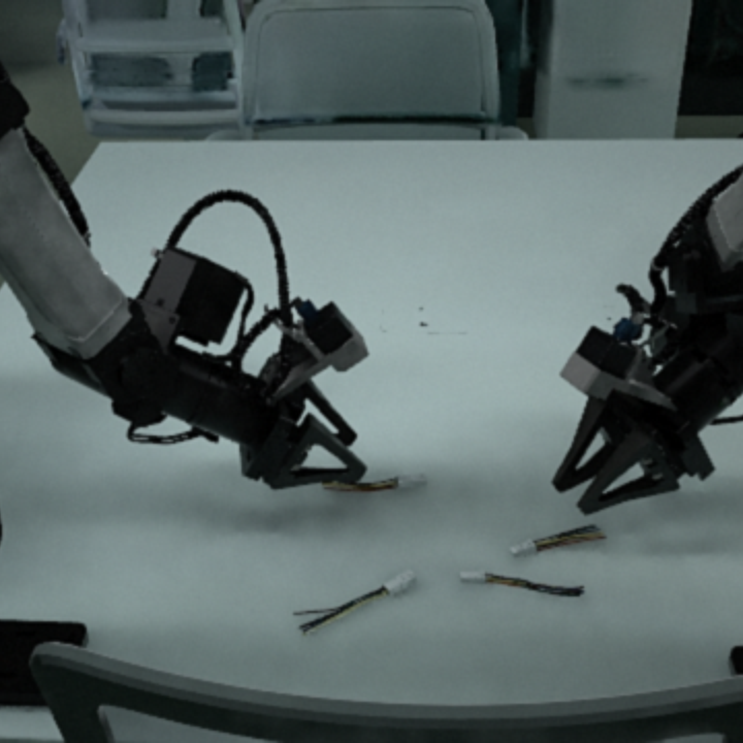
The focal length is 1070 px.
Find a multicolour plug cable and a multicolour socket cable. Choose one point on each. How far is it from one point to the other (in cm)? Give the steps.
Multicolour plug cable: pixel (531, 585), depth ≈ 83.5 cm
Multicolour socket cable: pixel (320, 622), depth ≈ 80.8 cm
Offset across the image ≈ 16.5 cm
Depth offset = 83.5 − 80.8 = 2.7 cm
Total distance = √(offset across the image² + depth offset²) = √(16.5² + 2.7²) = 16.7 cm
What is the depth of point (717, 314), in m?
0.897
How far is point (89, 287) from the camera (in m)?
0.738
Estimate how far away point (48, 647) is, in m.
0.588
